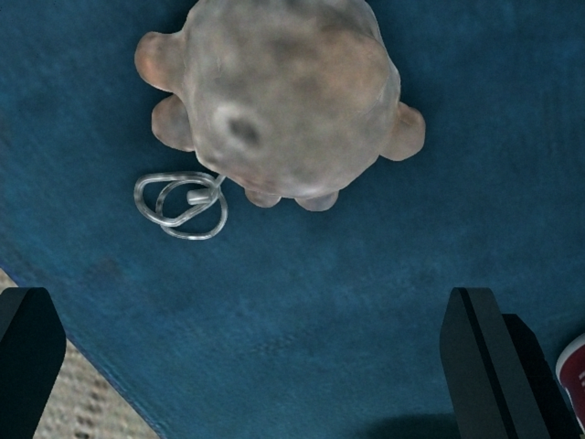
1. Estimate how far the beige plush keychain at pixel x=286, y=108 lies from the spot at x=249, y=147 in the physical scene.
Roughly 14 mm in a straight line.
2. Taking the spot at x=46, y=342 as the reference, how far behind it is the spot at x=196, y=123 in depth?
Just about 25 mm.
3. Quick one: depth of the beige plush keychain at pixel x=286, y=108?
125 mm, roughly.
